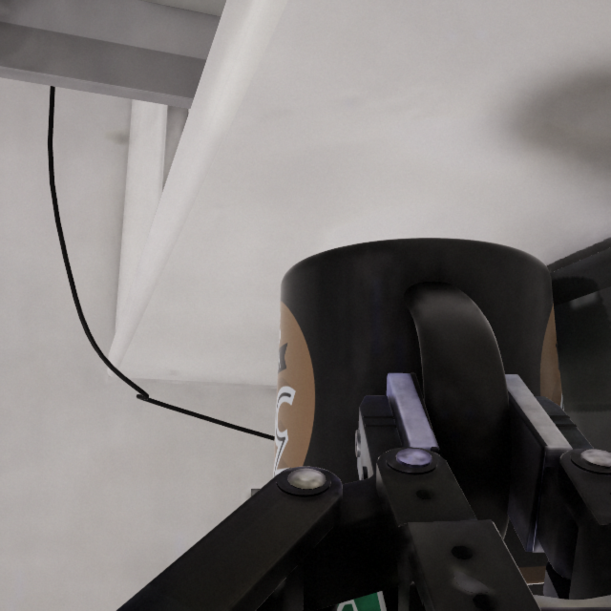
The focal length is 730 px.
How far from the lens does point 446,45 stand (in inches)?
11.11

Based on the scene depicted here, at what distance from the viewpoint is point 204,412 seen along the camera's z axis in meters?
1.168

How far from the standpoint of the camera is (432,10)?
0.858ft

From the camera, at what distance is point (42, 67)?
0.542 metres

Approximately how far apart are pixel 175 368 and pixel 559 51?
83.3 cm

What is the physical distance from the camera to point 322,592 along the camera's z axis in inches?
4.54

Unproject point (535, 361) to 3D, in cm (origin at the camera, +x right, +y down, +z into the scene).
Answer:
(6.3, 1.5, 20.0)

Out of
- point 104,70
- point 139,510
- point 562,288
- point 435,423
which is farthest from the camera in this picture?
point 139,510

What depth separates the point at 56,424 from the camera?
1.095 meters

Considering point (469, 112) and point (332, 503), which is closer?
point (332, 503)

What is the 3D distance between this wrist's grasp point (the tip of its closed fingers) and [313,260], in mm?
68

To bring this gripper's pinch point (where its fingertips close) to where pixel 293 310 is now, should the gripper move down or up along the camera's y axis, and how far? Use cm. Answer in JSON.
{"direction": "up", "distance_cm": 2.3}

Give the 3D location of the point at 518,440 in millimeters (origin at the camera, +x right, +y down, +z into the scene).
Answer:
(42, 26, 142)

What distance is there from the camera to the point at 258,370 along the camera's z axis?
1062 millimetres

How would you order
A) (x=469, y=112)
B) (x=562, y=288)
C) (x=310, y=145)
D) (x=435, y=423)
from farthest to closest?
(x=562, y=288), (x=310, y=145), (x=469, y=112), (x=435, y=423)

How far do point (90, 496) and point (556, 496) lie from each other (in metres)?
1.059

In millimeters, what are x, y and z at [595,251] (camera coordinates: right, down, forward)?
(208, -39, 522)

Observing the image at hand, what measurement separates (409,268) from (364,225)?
281 mm

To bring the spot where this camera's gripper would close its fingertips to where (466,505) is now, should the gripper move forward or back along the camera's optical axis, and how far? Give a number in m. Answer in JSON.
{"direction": "back", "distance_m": 0.059}

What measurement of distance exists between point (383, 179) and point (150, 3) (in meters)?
0.280

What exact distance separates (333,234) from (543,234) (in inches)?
5.55

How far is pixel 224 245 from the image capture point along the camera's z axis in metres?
0.517

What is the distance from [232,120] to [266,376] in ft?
2.619

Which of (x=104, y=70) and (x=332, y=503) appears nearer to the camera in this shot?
(x=332, y=503)

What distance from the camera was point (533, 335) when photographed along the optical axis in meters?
0.202

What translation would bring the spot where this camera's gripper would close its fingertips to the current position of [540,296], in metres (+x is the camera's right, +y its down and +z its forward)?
(0.035, -0.027, 0.043)

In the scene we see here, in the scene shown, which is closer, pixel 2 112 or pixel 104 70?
pixel 104 70
